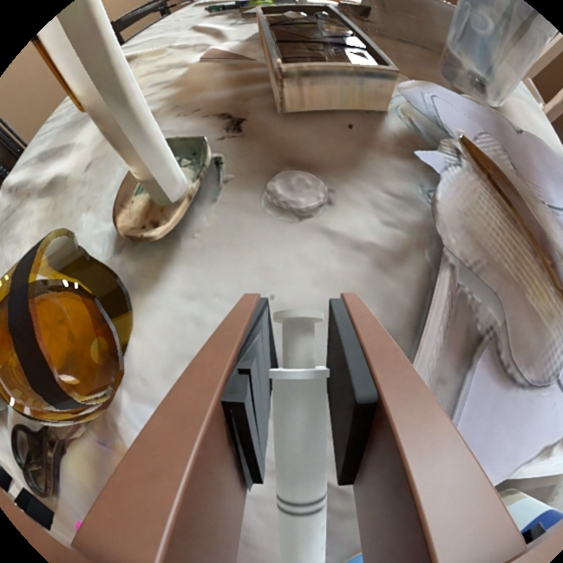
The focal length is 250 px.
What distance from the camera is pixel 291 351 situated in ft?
0.21

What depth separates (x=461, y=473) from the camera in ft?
0.05

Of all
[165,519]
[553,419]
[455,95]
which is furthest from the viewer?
[455,95]

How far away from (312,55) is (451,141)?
0.12 metres

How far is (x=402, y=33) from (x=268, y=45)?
255 mm

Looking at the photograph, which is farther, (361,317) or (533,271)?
(533,271)

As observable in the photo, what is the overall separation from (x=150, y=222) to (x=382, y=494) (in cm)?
15.5

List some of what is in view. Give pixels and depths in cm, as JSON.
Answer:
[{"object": "amber glass bottle", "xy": [16, 289], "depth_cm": 5.2}, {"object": "paper templates", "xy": [513, 383], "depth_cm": 8.0}, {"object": "white candle", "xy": [120, 97], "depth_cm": 6.4}, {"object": "plastic syringe", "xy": [306, 507], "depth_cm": 4.9}, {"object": "brown strip", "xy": [550, 252], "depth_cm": 9.2}]

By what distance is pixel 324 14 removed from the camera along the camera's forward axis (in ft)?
0.59

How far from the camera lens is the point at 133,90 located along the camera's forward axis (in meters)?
0.07

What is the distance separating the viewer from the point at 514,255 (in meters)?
0.10

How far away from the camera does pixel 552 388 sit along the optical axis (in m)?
0.07

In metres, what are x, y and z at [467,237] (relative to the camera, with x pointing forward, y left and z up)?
(0.101, -0.091, 0.023)

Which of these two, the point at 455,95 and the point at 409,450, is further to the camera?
the point at 455,95

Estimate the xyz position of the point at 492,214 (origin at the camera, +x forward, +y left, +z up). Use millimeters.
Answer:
(104, -116, 39)

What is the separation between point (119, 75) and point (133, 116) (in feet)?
0.07

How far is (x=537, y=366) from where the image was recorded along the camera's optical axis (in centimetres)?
7.8

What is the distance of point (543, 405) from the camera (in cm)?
7.3
